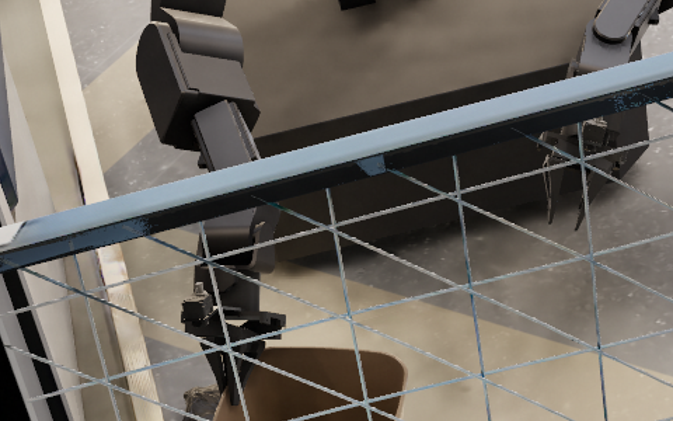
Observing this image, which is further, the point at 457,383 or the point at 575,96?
the point at 457,383

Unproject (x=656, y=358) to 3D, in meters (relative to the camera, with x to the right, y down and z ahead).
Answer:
(0.402, 0.186, 2.448)

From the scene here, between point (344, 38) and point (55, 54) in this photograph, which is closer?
point (344, 38)

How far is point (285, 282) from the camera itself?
2.69 m

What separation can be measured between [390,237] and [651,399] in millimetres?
496

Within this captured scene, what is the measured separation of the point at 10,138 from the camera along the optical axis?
7.549 feet

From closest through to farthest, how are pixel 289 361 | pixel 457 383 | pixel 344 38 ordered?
pixel 289 361 < pixel 457 383 < pixel 344 38

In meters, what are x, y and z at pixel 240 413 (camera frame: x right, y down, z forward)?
(-0.106, 0.225, 2.152)

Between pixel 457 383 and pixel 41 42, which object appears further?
pixel 41 42

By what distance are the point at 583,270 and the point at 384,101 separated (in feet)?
1.15

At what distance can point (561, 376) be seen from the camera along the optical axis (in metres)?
2.45

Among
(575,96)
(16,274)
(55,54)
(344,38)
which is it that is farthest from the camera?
(55,54)

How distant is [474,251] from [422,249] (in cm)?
7.4

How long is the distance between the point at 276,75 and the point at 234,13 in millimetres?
190

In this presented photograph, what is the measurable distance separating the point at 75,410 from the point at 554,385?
59.9cm

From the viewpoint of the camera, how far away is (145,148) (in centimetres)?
300.7

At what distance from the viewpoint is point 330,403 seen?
219.5cm

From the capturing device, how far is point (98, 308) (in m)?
2.56

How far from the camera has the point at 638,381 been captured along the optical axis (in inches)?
95.35

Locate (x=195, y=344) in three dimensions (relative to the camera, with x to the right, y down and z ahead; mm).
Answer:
(-190, 181, 2617)

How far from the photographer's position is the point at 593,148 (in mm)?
2245

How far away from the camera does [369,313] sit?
8.556 ft

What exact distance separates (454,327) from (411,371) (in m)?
0.10
